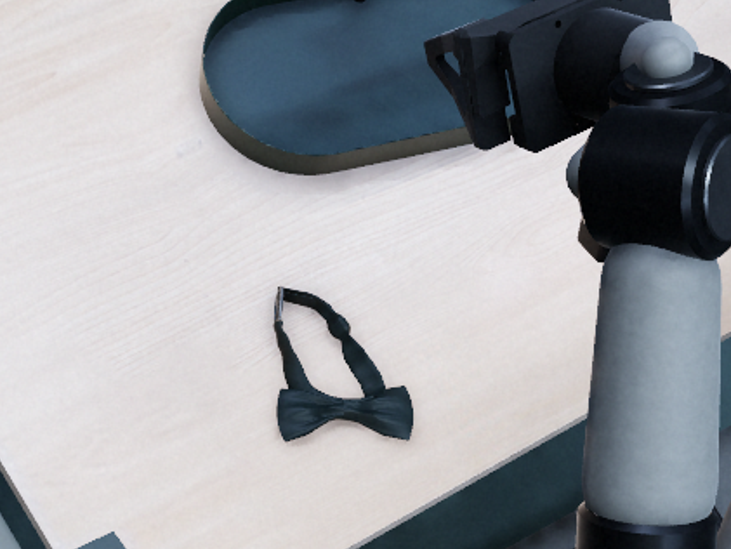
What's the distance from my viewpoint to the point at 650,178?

764 mm.

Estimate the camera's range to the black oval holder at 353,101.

1389 mm.

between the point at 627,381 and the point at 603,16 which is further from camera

The point at 603,16.

